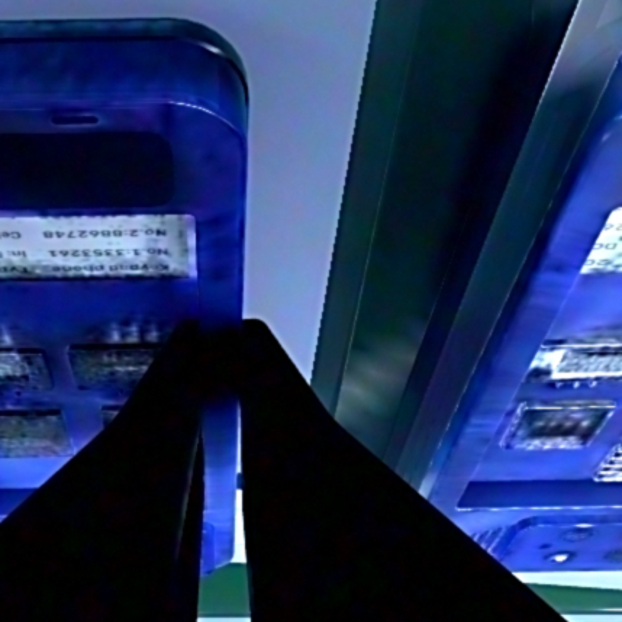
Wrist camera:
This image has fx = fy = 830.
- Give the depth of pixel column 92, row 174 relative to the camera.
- 8.2cm
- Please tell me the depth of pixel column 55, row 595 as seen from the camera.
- 5.4cm
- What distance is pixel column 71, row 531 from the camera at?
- 6.2cm
